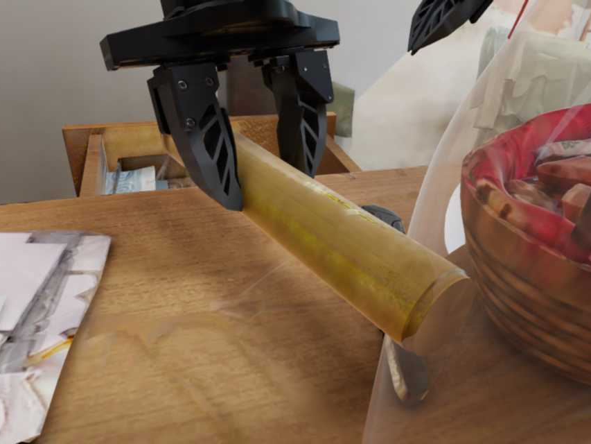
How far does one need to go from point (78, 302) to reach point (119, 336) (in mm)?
34

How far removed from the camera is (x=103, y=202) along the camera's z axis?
368 millimetres

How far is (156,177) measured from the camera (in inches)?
25.35

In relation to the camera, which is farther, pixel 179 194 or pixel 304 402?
pixel 179 194

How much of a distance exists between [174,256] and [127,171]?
1.173 ft

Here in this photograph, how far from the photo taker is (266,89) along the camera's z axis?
2.318 feet

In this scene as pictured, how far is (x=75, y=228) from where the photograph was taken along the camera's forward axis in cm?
33.5

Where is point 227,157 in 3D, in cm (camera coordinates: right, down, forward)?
(-3.9, -3.7, 25.4)

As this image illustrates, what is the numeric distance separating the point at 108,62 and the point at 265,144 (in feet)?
1.52

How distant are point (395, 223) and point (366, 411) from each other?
6.15 inches

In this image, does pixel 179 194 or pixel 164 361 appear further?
pixel 179 194

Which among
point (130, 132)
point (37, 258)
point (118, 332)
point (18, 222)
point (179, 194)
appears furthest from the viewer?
point (130, 132)

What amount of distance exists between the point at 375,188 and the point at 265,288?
17.7cm

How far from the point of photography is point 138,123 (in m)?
0.62

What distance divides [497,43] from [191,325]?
4.063 feet

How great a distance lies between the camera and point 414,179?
17.39 inches

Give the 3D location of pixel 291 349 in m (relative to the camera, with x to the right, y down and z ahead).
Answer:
(-0.002, 0.071, 0.250)

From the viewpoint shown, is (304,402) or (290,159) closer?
(304,402)

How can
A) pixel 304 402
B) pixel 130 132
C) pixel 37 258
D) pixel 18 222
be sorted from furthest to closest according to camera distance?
pixel 130 132 → pixel 18 222 → pixel 37 258 → pixel 304 402

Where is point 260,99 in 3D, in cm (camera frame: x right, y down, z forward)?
(-5.5, -19.4, 71.3)

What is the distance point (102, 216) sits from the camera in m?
0.35

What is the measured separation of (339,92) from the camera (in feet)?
4.35

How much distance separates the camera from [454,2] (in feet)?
1.59
